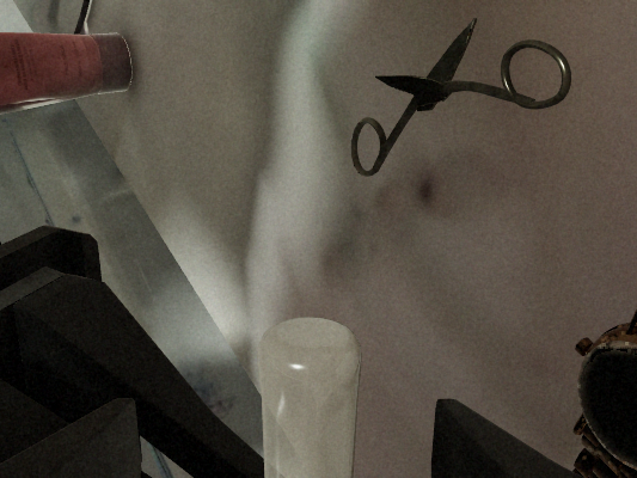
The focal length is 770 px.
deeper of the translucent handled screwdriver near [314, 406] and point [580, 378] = point [580, 378]
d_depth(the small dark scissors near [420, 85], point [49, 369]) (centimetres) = 9.7
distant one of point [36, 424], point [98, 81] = point [98, 81]
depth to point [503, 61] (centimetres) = 22.1
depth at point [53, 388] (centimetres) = 15.6
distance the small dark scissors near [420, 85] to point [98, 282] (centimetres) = 13.3
